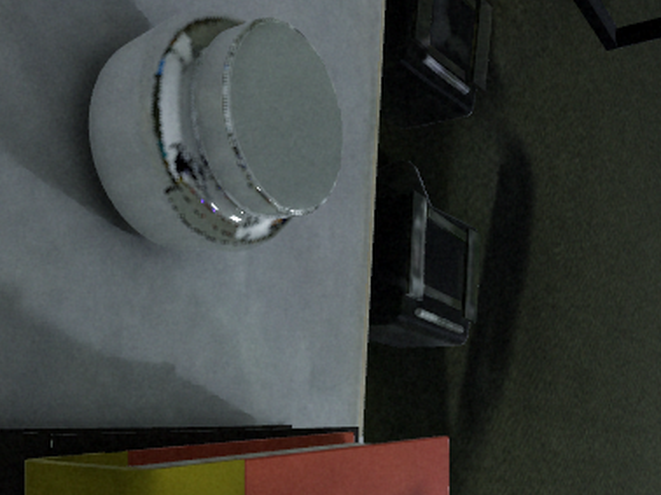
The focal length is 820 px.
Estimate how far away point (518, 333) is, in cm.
177.3
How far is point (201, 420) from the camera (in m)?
0.32
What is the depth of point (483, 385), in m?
1.62
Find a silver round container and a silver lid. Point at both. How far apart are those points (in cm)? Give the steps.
Silver round container: at (160, 100), depth ~ 24.9 cm
Silver lid: at (261, 112), depth ~ 25.6 cm
Gap across the image ~ 3.1 cm
Depth gap = 25.6 - 24.9 = 0.7 cm
Total distance = sqrt(gap across the image**2 + depth gap**2) = sqrt(3.1**2 + 0.7**2) = 3.2 cm
